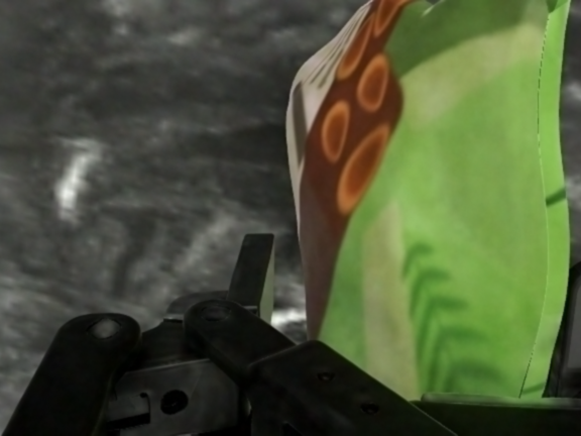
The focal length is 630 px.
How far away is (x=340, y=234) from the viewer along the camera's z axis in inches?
5.95

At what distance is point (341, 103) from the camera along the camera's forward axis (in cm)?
15.8

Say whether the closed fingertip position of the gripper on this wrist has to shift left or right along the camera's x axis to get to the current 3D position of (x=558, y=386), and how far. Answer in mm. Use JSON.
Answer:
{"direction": "right", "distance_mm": 105}

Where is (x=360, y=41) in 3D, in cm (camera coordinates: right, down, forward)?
(1.8, -4.4, 15.8)

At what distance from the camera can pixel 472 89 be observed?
4.46 inches

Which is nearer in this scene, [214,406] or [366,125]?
[214,406]

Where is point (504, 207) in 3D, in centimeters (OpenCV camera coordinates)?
(4.0, -0.2, 11.5)

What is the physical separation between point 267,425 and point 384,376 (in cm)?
6.2

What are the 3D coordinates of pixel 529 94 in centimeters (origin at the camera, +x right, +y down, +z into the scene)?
(4.1, -2.1, 10.7)

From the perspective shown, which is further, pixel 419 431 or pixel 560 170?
pixel 560 170

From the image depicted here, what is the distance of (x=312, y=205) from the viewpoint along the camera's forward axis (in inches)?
6.64

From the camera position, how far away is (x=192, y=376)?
0.358 ft

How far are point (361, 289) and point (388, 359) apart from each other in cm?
1.7

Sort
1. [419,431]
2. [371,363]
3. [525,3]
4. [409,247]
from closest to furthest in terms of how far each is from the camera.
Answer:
1. [419,431]
2. [525,3]
3. [409,247]
4. [371,363]

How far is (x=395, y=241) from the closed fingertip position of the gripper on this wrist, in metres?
0.038

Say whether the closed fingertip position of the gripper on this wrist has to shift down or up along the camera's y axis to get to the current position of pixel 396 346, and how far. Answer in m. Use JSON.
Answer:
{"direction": "down", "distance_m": 0.019}

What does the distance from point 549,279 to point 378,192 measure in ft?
0.129

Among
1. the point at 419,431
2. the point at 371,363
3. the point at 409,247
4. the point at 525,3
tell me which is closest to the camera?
the point at 419,431

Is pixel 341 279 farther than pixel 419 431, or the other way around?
pixel 341 279

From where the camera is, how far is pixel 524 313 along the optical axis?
11.8cm

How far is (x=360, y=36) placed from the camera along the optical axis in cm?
15.9

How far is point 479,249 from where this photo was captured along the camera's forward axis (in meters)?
0.122

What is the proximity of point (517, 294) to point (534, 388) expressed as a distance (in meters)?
0.022

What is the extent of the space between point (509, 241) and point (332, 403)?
5.4cm

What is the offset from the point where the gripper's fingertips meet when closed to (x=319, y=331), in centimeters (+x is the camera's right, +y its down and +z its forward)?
(-3.2, 2.2, 0.4)

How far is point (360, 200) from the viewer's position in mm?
142
